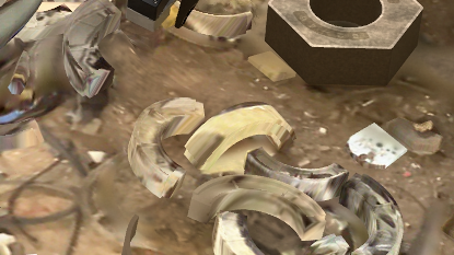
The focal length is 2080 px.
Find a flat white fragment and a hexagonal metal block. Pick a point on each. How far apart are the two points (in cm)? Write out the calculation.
Flat white fragment: at (379, 154), depth ≈ 188.1 cm
Hexagonal metal block: at (379, 38), depth ≈ 194.6 cm
Gap in the image plane ≈ 10.6 cm
Depth gap = 194.6 - 188.1 = 6.5 cm
Total distance = √(gap in the image plane² + depth gap²) = √(10.6² + 6.5²) = 12.4 cm
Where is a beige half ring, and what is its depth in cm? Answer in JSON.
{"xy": [164, 123], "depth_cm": 183.1}
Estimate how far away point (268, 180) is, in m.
1.801
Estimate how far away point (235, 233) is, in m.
1.743
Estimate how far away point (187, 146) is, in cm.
183.0
